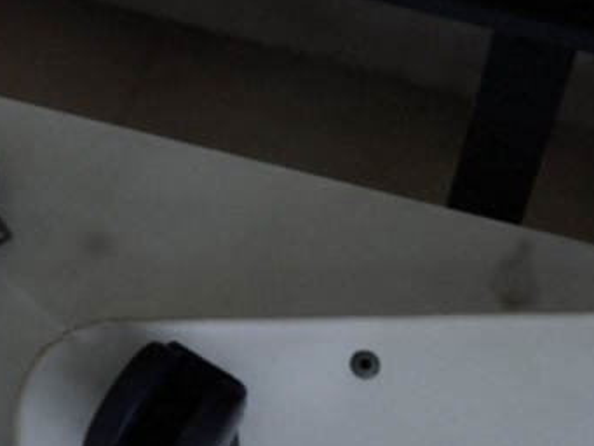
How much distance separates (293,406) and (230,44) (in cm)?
86.2

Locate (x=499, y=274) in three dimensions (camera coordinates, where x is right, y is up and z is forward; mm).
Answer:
(86, -22, 706)

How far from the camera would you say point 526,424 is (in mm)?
552

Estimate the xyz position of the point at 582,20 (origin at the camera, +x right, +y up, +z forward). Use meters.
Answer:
(0.136, 0.096, 0.785)

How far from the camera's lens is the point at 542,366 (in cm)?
56.1

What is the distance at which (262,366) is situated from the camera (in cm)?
54.8

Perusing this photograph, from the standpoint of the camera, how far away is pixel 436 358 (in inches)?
21.93

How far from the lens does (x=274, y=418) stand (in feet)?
1.78

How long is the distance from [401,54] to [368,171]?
0.18 m

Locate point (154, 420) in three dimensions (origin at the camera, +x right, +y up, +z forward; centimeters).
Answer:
(-4.2, -5.8, 49.2)

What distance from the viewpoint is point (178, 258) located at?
0.69 meters

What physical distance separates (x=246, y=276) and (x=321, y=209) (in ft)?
0.16

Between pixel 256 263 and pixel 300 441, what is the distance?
6.54 inches

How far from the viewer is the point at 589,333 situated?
1.863ft

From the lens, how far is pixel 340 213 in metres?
0.72

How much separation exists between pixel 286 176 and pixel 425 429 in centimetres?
20.6

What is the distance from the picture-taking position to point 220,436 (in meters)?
0.48
